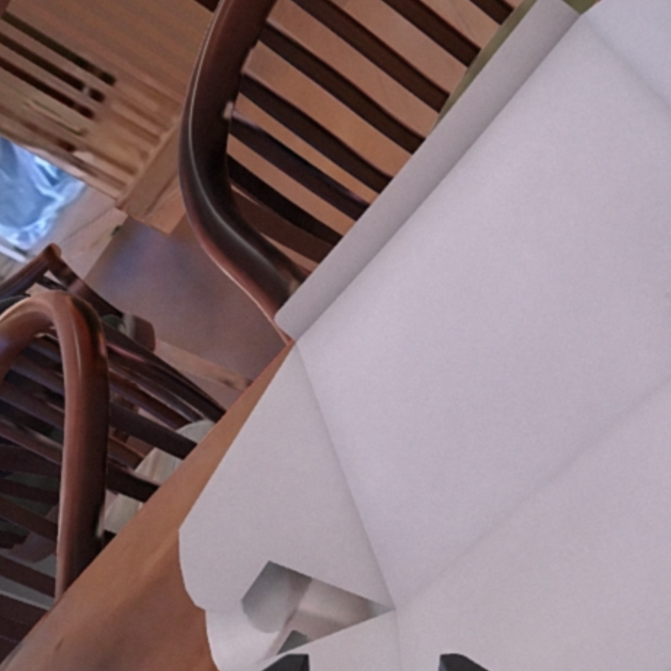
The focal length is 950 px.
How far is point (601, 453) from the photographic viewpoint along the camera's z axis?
252 mm

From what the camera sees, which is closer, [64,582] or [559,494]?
[559,494]

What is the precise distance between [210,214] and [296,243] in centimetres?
13.2

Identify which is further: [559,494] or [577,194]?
[577,194]

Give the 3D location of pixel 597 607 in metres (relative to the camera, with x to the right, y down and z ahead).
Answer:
(0.063, 0.066, 0.229)

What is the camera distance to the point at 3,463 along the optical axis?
1.731 metres

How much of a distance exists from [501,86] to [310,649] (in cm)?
19.2

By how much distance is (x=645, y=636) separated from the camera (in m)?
0.214

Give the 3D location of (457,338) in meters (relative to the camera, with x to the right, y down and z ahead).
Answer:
(0.039, 0.001, 0.305)

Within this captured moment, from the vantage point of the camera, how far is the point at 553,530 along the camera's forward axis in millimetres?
253

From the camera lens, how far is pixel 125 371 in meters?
1.331

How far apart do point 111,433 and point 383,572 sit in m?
1.600

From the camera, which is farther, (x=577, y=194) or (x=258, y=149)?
(x=258, y=149)

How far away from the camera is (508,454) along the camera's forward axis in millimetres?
277

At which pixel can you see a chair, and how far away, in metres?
(102, 342), 1.109 metres

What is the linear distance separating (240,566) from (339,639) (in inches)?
1.67

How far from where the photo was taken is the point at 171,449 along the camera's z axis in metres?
1.092

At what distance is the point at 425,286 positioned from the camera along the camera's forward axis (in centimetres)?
32.3
